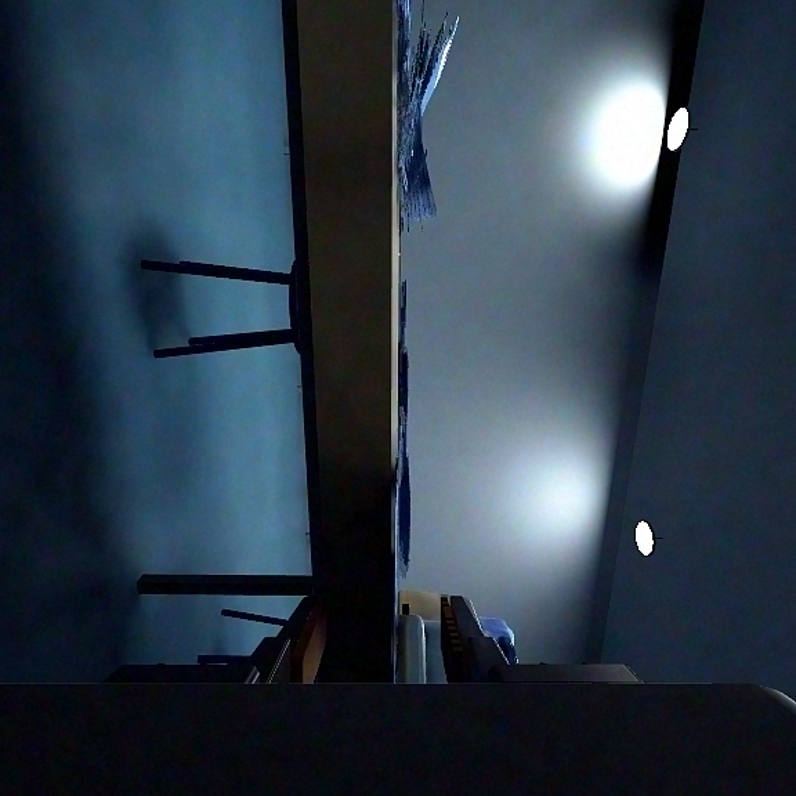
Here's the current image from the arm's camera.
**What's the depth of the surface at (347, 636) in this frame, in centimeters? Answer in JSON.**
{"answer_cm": 19.2}

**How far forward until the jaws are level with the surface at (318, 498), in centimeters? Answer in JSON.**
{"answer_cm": 21.4}

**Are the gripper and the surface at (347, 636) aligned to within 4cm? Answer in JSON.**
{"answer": true}

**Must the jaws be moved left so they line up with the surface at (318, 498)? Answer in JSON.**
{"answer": true}

